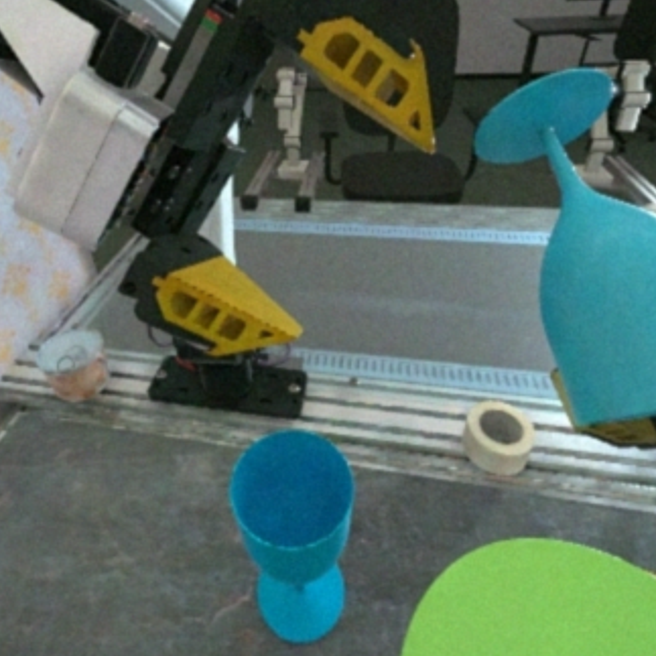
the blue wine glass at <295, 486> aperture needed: 68 millimetres
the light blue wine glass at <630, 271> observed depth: 191 millimetres
